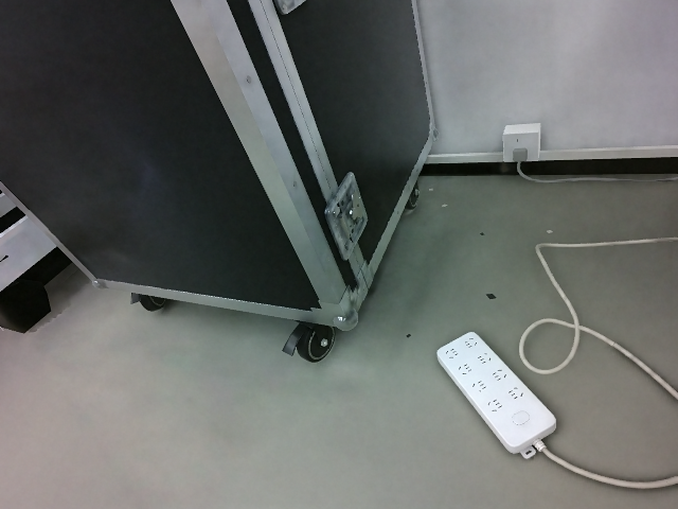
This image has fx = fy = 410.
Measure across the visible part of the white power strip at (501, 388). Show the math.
Real size ~ 9.5 cm
Edges: (477, 412), (516, 375)
Size in pixels = sqrt((516 - 477)**2 + (412 - 375)**2) = 54 px
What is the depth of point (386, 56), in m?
0.84
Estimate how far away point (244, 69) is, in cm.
47.5
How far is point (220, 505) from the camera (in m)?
0.74
